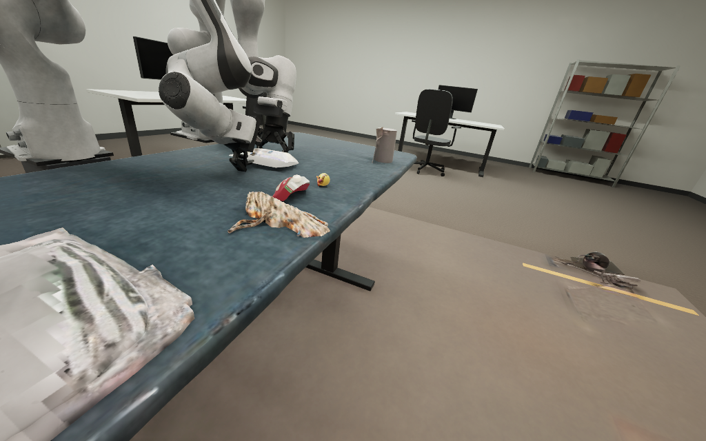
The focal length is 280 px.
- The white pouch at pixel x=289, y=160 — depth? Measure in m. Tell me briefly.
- Approximately 0.886 metres.
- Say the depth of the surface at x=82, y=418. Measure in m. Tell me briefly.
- It's roughly 0.220 metres from the lens.
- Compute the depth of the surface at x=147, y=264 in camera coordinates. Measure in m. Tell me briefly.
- Roughly 0.397 metres from the viewpoint.
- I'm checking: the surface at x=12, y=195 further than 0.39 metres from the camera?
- Yep
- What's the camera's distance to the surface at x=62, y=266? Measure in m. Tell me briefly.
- It's about 0.324 metres away.
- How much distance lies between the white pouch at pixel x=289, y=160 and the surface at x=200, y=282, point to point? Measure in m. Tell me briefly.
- Roughly 0.581 metres.
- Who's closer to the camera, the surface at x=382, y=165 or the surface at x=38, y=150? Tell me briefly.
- the surface at x=38, y=150
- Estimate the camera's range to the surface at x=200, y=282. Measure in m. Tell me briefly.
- Roughly 0.375 metres.
